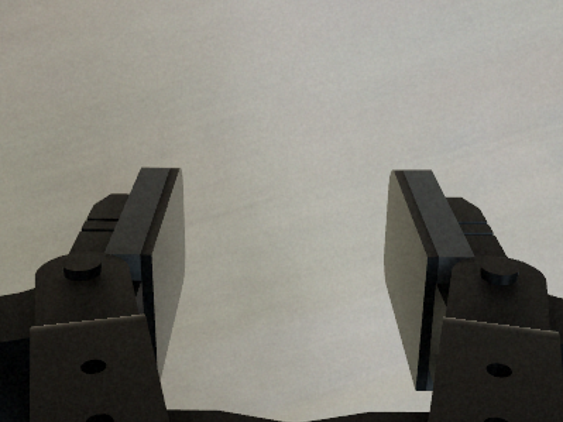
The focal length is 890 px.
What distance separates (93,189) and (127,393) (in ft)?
0.686

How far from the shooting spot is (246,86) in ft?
0.914

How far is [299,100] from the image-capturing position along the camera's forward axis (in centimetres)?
28.2

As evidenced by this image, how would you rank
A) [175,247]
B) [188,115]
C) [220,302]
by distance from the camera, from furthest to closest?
[220,302] → [188,115] → [175,247]

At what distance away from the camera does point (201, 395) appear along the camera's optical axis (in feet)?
1.043

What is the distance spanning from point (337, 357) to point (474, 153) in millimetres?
87

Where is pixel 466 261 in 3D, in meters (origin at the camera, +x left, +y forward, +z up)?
(-0.025, 0.120, -0.007)

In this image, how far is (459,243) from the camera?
12.7 cm

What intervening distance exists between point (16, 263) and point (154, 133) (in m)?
0.063

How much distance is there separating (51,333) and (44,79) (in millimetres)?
192

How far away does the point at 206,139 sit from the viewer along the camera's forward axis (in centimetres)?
28.3

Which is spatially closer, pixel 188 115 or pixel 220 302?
pixel 188 115

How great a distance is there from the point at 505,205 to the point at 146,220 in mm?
196

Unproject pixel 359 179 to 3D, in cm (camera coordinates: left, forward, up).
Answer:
(-2.5, 29.4, 1.0)

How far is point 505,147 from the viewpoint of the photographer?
0.970 ft

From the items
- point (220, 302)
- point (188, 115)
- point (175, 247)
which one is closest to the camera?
point (175, 247)

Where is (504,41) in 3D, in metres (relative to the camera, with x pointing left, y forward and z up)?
(-0.070, 0.283, 0.053)

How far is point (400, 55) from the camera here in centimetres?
28.0

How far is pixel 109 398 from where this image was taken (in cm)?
8.2

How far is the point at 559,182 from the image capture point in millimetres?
303

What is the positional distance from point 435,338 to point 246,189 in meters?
0.171

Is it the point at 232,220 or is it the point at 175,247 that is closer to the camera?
the point at 175,247

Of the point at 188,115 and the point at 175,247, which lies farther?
the point at 188,115
